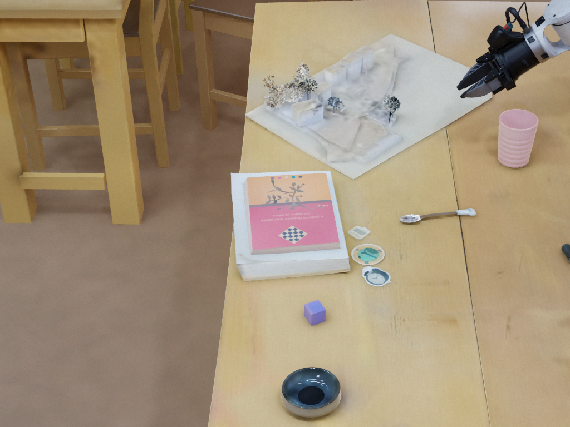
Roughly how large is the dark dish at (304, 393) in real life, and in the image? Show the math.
Physical size ≈ 9.5 cm
Edges: (281, 392), (340, 392)
Size in pixels = 340 - 281 = 59 px
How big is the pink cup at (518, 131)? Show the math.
Physical size ≈ 12.2 cm
Edges: (517, 167), (519, 109)
Size in pixels = √((519 - 517)² + (167 - 109)²) = 58 px
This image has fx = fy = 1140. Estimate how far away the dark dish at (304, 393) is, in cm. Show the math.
Distance from the camera = focal length · physical size / size in pixels = 1140 · 9.5 / 59 = 183.6 cm
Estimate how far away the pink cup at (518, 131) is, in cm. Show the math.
Distance from the camera = focal length · physical size / size in pixels = 1140 · 12.2 / 58 = 239.8 cm
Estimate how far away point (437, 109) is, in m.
2.56
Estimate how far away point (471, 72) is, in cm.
230.3
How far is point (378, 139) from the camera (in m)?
2.46
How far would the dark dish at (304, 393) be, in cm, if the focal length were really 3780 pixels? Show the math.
Distance from the camera = focal length · physical size / size in pixels = 3780 · 9.5 / 59 = 608.6 cm
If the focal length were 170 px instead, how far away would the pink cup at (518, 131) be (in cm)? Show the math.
Distance from the camera = focal length · physical size / size in pixels = 170 · 12.2 / 58 = 35.8 cm
